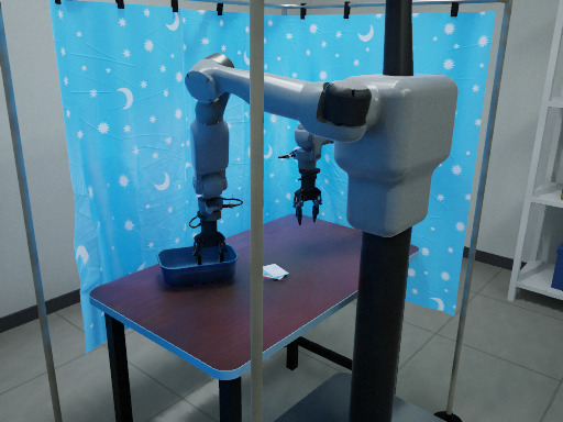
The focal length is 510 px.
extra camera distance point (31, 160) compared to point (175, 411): 0.47 meters.
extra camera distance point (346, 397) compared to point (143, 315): 0.44 meters.
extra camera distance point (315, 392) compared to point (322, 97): 0.74 meters.
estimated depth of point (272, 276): 1.58 meters.
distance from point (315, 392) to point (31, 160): 1.80 meters.
